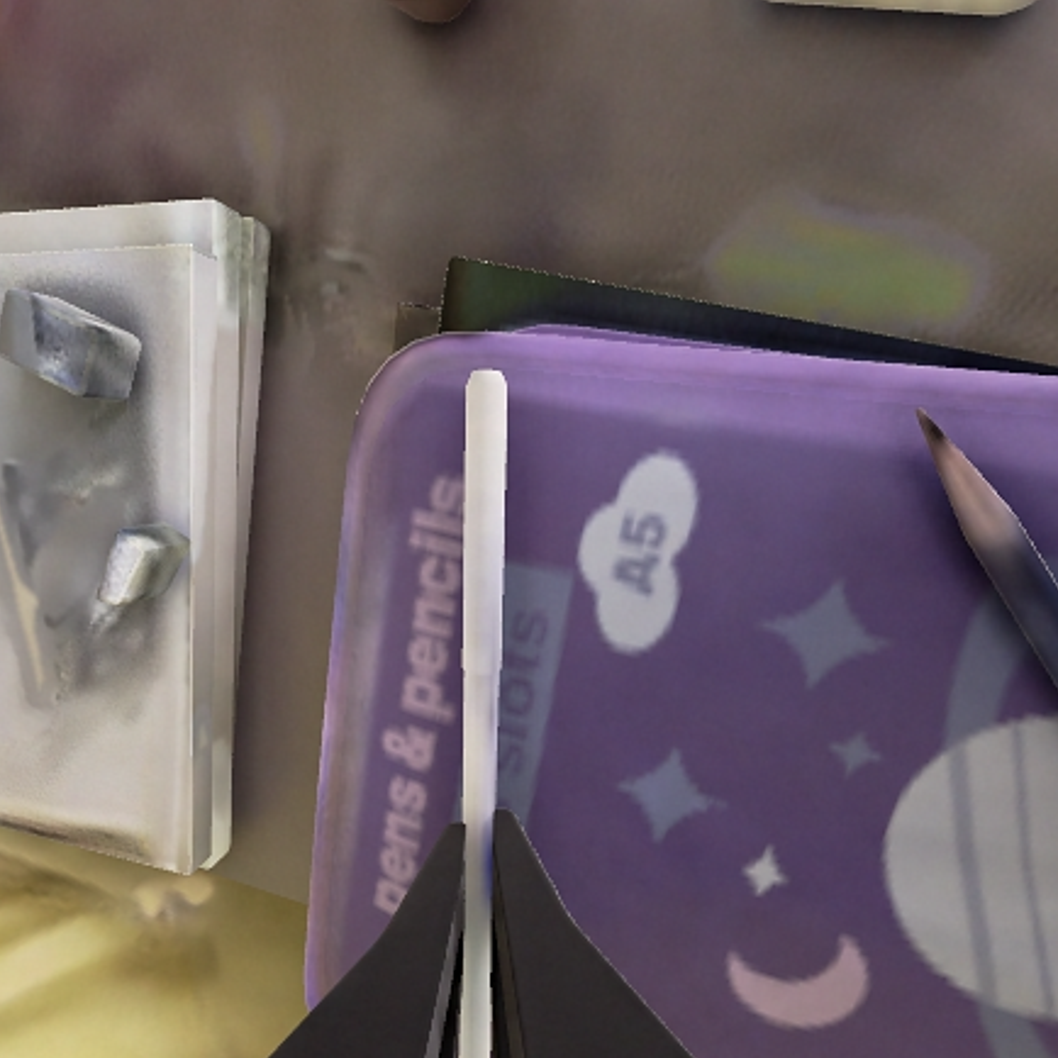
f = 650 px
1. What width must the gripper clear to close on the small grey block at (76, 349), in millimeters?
23 mm
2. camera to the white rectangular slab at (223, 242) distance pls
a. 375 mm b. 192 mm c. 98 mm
b.
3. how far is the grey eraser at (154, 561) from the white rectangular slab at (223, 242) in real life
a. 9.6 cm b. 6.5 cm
a.
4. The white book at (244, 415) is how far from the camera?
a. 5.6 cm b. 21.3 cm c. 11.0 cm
b.
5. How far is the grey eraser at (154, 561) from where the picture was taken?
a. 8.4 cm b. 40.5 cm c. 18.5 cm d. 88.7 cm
c.
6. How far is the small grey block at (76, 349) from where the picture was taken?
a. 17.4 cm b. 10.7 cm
a.
